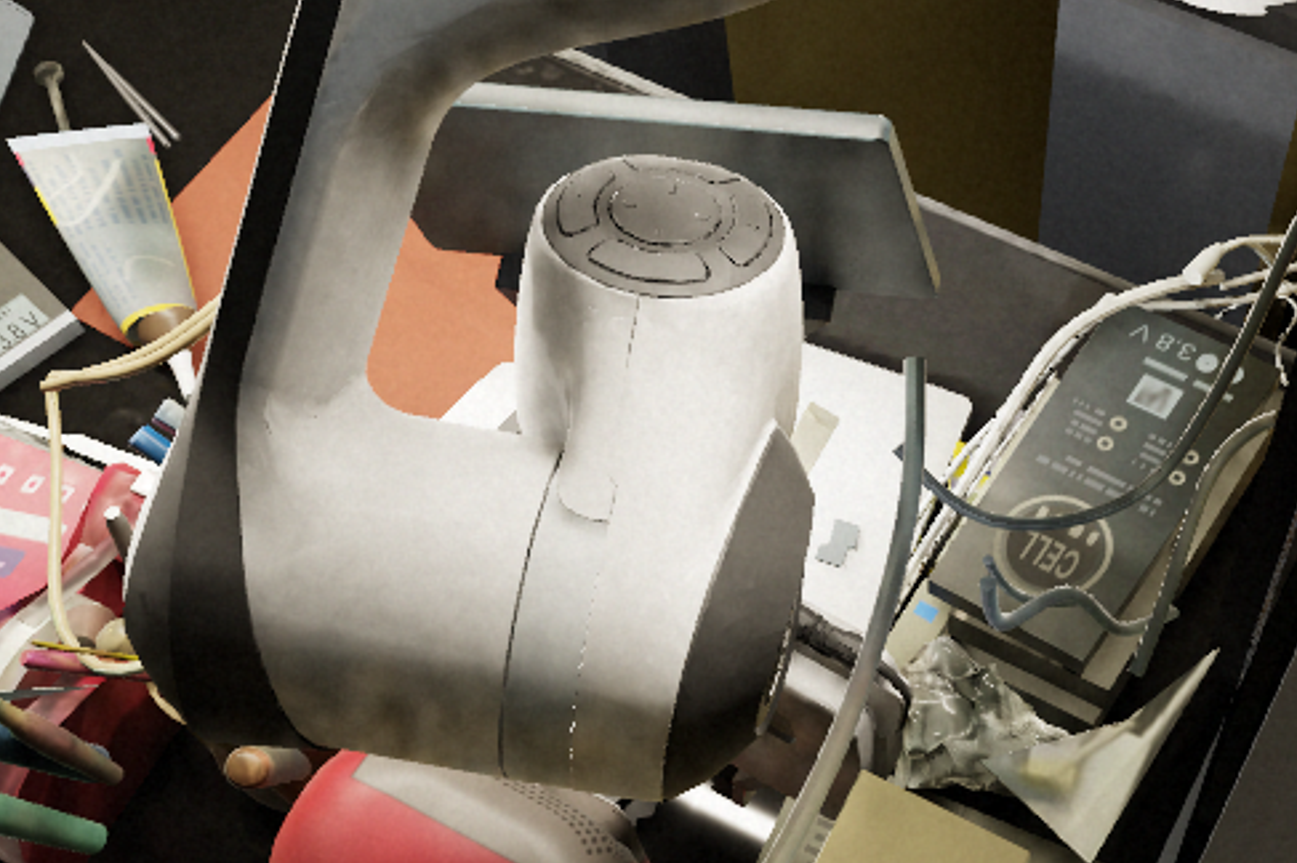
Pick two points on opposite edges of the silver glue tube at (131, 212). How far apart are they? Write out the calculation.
Actual span: about 5.7 cm
Endpoints: (69, 247), (167, 192)
Span in pixels = sqrt((167 - 69)^2 + (247 - 192)^2) = 112 px
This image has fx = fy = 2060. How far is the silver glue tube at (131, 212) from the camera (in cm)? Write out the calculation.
Distance from the camera = focal length * actual span / span in pixels = 2060 * 5.7 / 112 = 104.8 cm
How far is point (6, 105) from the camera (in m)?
1.062
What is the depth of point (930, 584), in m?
0.856
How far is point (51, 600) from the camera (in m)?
0.774
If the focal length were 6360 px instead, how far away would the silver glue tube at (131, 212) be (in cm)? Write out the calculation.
Distance from the camera = focal length * actual span / span in pixels = 6360 * 5.7 / 112 = 323.7 cm
